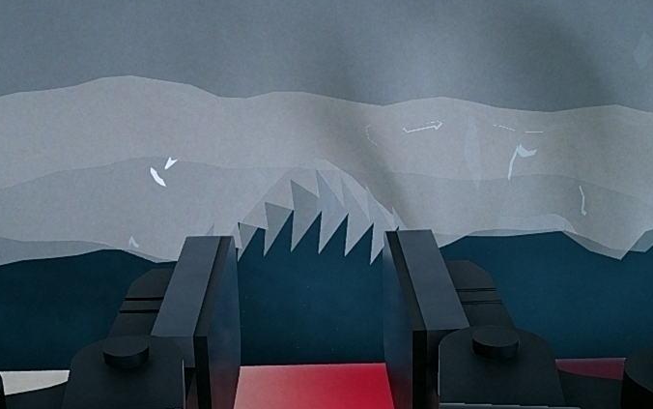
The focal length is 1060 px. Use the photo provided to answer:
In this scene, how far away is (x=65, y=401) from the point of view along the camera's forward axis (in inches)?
4.12

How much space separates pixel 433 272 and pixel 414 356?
1.8 centimetres

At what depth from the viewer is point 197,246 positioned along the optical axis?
14.8 centimetres

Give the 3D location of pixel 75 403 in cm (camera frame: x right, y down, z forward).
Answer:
(-2.5, 2.0, 10.4)

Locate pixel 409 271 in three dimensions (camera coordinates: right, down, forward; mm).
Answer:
(11, 9, 138)

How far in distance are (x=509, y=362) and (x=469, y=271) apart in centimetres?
3.8

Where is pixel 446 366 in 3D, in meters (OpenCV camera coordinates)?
(0.012, 0.017, 0.110)

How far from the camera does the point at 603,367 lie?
161 millimetres

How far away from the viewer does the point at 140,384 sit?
0.108m

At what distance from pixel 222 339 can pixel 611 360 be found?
65 mm

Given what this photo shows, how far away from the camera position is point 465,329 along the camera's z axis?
11.9 centimetres

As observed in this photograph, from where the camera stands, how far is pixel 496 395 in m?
0.104

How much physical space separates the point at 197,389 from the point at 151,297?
0.074ft

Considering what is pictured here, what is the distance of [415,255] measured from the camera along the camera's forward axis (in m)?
0.143

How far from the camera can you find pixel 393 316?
0.473ft

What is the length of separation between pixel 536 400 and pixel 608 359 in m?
0.068

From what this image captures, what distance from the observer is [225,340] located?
14.0cm
